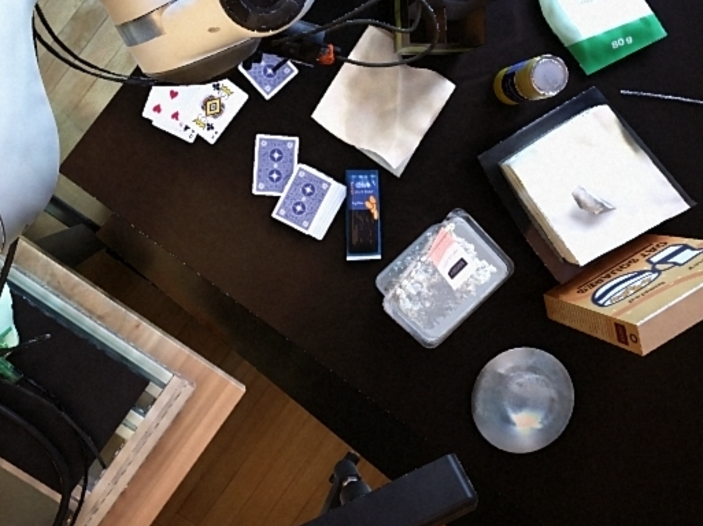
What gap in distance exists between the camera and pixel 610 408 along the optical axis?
1310 millimetres

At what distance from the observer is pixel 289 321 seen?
1207 mm

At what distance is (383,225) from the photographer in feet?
3.981

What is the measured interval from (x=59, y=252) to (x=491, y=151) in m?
0.732

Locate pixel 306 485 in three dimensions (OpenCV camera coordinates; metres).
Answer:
(-0.114, 0.552, 2.006)

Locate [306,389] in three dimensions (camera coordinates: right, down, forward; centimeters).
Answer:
(-8.7, 24.1, 152.8)

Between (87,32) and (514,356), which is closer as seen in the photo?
(514,356)

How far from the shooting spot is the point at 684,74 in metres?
1.266

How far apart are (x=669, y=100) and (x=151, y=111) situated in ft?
2.645

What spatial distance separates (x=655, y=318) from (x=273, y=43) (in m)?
0.582

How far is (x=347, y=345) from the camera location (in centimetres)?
122.6

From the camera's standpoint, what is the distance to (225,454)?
1.963 meters

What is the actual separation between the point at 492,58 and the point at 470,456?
623 mm

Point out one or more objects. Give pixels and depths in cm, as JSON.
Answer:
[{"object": "blue snack packet", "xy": [365, 214], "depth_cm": 119.0}, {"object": "clear plastic snack container", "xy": [465, 266], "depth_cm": 116.4}, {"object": "cereal box", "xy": [662, 284], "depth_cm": 106.7}, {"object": "beige paper napkin", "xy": [358, 117], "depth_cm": 118.0}, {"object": "snack bag", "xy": [621, 25], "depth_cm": 120.8}, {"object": "court card", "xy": [203, 111], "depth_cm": 114.6}]

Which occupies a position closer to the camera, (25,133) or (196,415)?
(25,133)

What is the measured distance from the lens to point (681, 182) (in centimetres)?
128.6

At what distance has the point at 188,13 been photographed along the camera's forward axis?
591 mm
